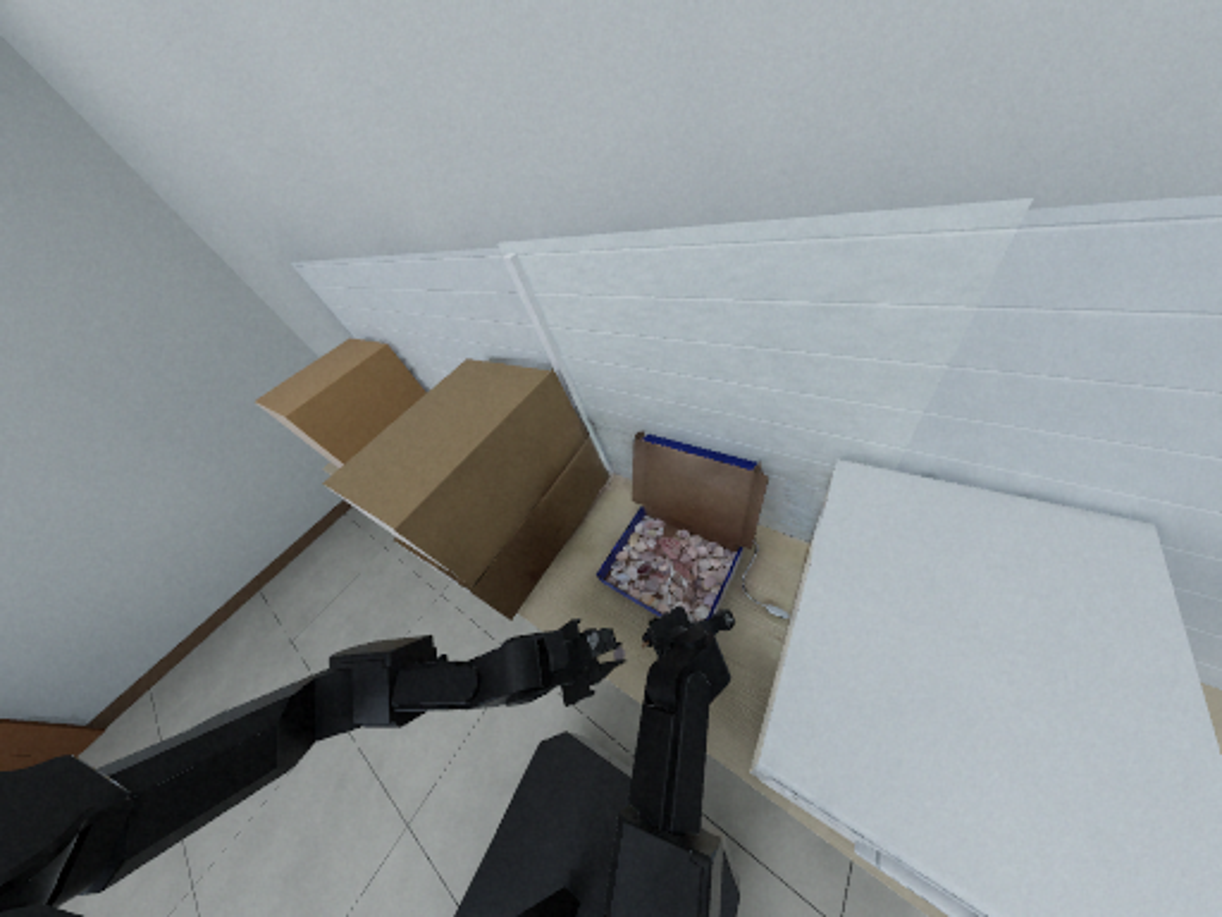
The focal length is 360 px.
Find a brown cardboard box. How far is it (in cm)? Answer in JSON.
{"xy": [533, 545], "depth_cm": 86.9}
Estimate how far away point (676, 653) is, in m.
0.49
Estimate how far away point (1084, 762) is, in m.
0.31
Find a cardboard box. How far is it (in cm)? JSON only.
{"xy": [667, 478], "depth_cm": 85.6}
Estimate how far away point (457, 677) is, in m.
0.47
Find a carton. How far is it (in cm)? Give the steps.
Position in the image: (480, 411)
Opposite edges: (397, 536), (524, 367)
Span in the image = √((524 - 397)² + (536 - 367)²) = 211 px
True span ≈ 44.3 cm
Distance from the camera = focal length · true span / span in the image = 360 · 44.3 / 211 = 75.6 cm
